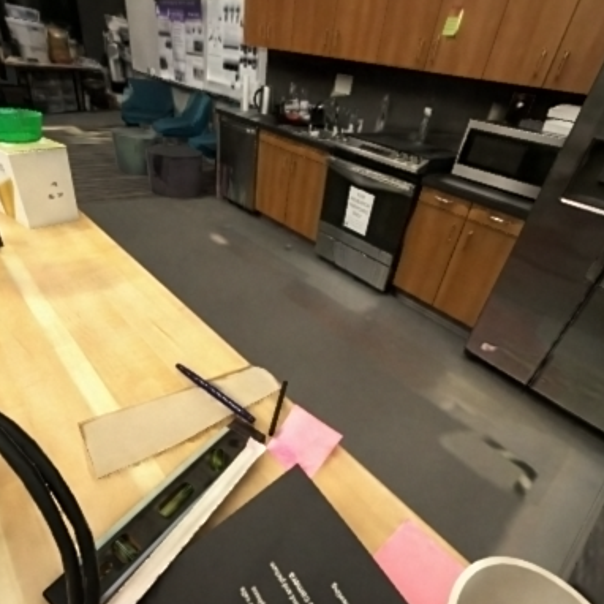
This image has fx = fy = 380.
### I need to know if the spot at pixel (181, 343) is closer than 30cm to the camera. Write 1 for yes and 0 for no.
0

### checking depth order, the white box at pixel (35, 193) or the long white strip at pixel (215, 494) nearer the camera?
the long white strip

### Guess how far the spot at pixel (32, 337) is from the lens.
52cm

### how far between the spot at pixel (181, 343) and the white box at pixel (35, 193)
54cm

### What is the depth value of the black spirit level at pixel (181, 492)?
34cm

